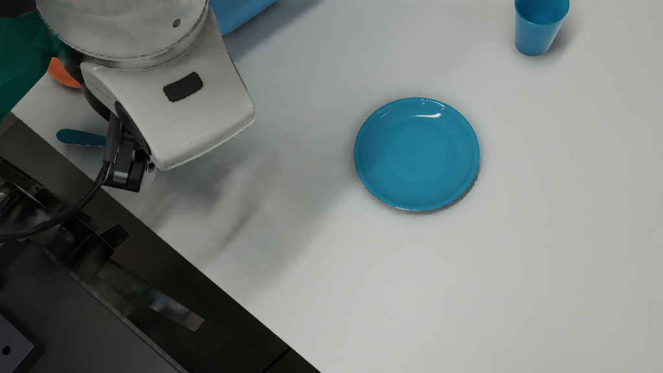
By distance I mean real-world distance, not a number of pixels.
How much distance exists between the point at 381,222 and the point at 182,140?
219 millimetres

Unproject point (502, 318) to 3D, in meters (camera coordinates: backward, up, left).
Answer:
(-0.506, -0.097, -0.125)

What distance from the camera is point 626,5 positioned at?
588 mm

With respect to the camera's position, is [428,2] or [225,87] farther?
[428,2]

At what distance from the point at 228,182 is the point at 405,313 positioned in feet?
0.595

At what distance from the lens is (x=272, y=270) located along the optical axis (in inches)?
21.34

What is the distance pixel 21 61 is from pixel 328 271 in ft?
0.864

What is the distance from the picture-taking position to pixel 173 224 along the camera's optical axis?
56.7 cm

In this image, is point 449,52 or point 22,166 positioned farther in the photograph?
point 22,166

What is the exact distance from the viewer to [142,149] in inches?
20.63

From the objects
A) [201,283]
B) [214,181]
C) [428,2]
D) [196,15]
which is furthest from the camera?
[201,283]

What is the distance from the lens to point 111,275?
572 millimetres

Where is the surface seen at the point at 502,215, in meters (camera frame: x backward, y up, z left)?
(-0.535, -0.022, -0.132)

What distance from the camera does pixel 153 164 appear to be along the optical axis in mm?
515

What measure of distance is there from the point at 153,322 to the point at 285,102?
2.460ft

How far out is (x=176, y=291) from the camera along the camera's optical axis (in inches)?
48.67

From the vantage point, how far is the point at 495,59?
0.585 metres
